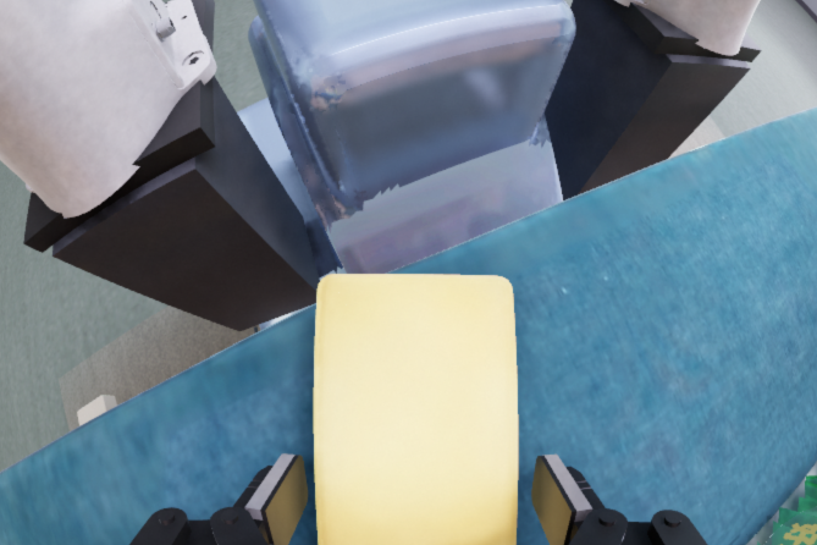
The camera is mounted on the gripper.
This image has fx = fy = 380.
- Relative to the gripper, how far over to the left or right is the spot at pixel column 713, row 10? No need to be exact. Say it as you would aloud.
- Right twenty-three centimetres.
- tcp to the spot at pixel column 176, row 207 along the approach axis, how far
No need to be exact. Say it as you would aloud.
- Nine centimetres.
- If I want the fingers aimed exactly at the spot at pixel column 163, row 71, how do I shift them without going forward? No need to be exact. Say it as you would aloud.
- Left fifteen centimetres, up twenty centimetres.
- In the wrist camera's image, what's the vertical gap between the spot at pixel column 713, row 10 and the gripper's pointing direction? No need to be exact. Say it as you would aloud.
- Up twenty-nine centimetres.
